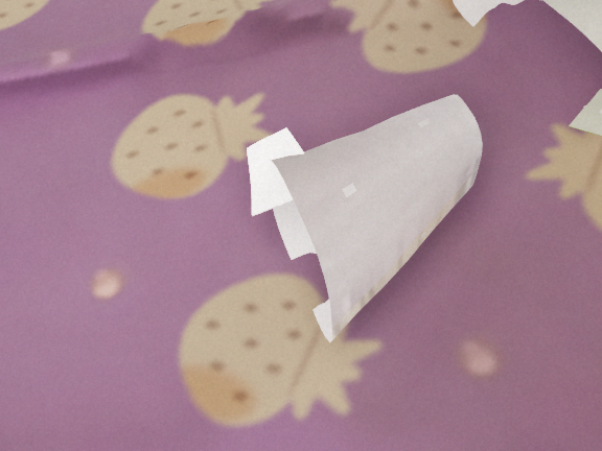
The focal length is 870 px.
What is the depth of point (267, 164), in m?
0.20
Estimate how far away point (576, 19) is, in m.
0.22
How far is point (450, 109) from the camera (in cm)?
20.8
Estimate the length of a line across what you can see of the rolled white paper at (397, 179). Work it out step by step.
True size ≈ 5.7 cm
Edge pixels: (285, 247), (479, 130)
Size in the image = √((479 − 285)² + (247 − 130)²) = 227 px
